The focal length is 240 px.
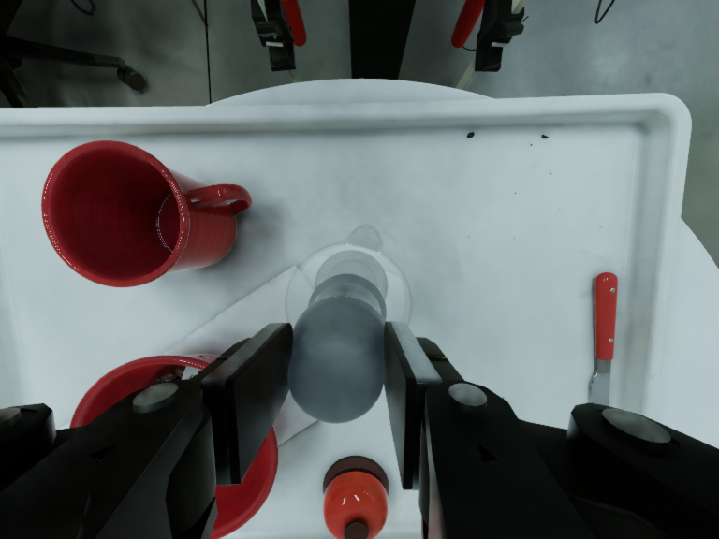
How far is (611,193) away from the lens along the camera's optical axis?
9.14 inches

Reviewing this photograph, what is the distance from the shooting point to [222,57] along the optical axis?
0.887 metres

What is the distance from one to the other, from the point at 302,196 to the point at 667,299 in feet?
1.127

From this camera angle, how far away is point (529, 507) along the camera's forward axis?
0.071 feet

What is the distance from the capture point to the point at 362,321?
3.11 inches

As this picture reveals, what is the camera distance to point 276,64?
0.740ft

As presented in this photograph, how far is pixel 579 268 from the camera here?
23.9cm

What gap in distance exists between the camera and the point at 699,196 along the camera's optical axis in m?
0.953

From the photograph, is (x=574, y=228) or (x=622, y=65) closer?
(x=574, y=228)

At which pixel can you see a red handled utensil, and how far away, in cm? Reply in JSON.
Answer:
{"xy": [608, 319], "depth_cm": 23.4}

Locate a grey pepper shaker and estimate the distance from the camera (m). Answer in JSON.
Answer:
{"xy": [330, 358], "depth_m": 0.066}

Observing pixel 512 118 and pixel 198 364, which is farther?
pixel 512 118

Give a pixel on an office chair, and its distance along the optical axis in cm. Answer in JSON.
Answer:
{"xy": [7, 63], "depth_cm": 76.8}

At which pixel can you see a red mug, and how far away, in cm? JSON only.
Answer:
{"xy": [129, 241], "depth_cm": 20.2}

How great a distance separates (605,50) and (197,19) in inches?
58.46

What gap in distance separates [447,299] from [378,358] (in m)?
0.190

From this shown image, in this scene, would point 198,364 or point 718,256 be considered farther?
point 718,256

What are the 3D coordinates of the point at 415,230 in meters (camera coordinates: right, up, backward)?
(0.054, 0.037, -0.234)

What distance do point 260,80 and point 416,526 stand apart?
123.8 cm

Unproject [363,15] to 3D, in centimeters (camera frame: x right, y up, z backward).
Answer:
(0.5, 30.4, -29.2)

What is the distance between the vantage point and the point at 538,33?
2.909ft
